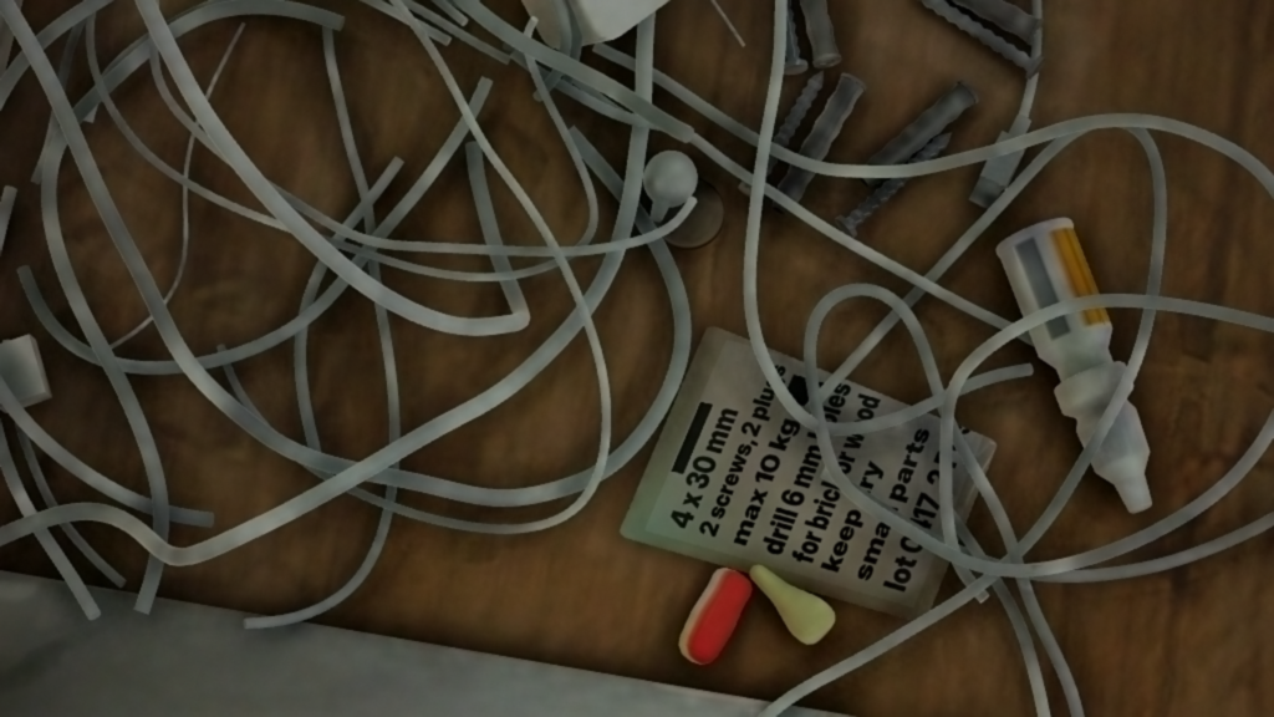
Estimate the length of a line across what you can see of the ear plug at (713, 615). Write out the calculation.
True size: about 2.5 cm
Endpoints: (691, 661), (736, 571)
Size in the image = sqrt((736 - 691)^2 + (661 - 571)^2) = 101 px
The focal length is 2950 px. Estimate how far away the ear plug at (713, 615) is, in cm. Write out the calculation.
Depth = focal length * true size / size in the image = 2950 * 2.5 / 101 = 73.0 cm
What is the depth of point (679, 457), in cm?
75.4
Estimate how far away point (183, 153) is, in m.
0.785
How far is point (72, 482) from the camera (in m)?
0.765
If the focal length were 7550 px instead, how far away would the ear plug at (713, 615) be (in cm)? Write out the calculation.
Depth = focal length * true size / size in the image = 7550 * 2.5 / 101 = 186.9 cm
